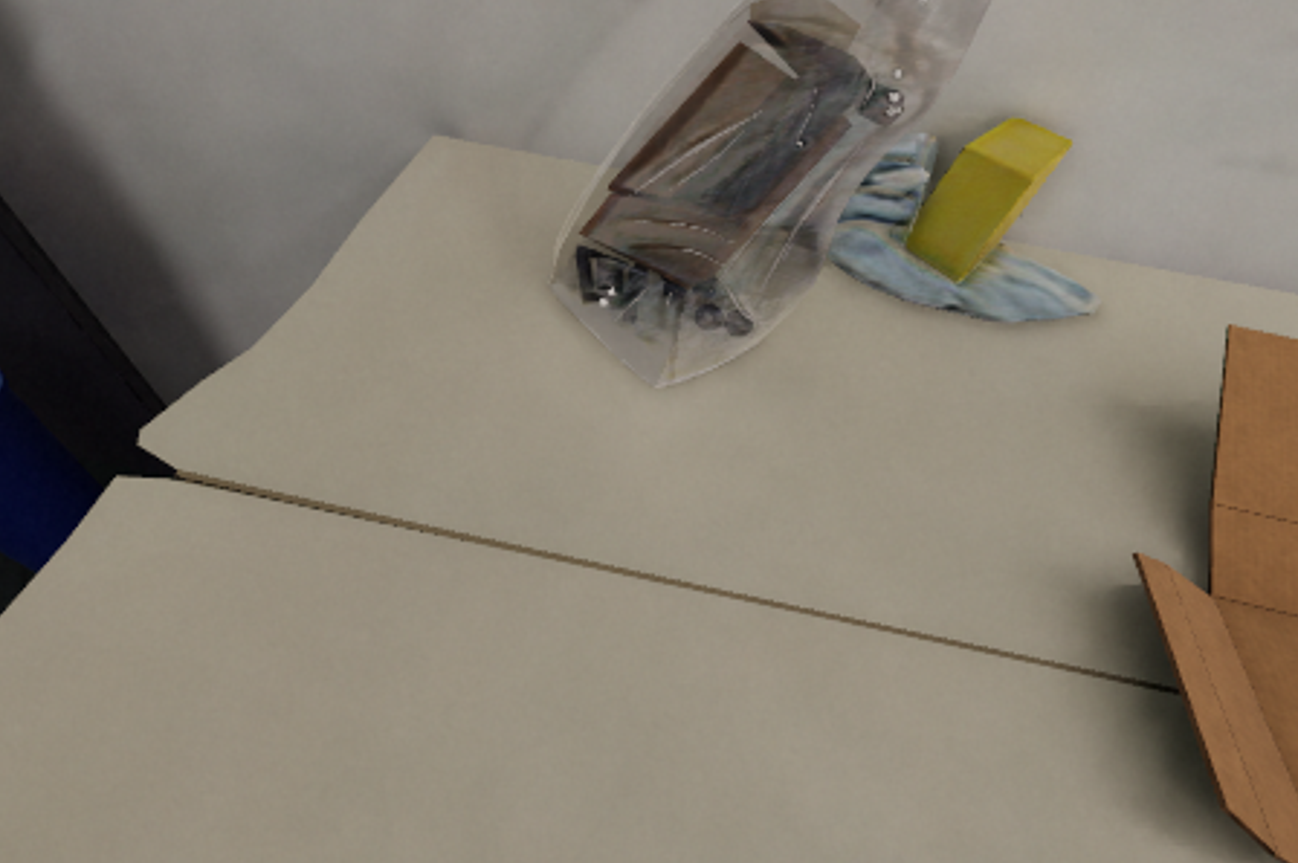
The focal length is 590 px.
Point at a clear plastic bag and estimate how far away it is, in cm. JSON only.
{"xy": [728, 192], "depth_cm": 31.3}
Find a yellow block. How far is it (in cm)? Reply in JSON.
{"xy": [983, 169], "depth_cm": 43.7}
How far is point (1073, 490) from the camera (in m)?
0.367
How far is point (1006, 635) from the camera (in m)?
0.299
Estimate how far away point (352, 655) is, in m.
0.259
